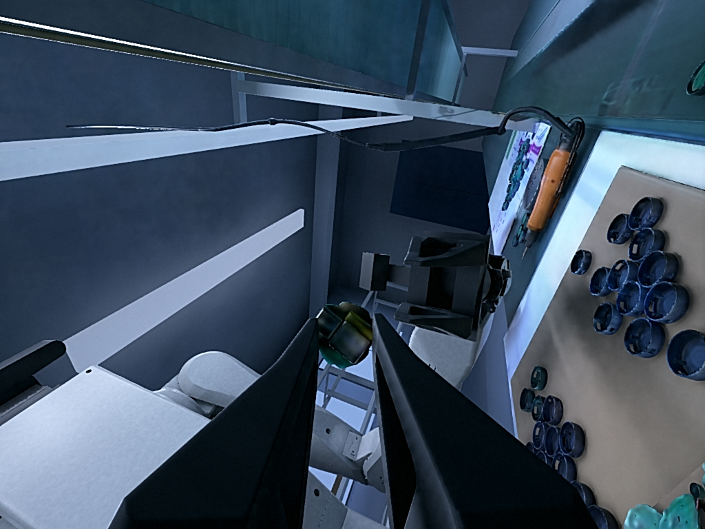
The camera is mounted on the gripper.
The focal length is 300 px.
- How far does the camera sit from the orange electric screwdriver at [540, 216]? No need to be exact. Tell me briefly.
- 56 cm from the camera.
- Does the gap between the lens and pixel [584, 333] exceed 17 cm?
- Yes.
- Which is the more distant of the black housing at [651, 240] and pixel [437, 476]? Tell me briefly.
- I think the black housing at [651, 240].
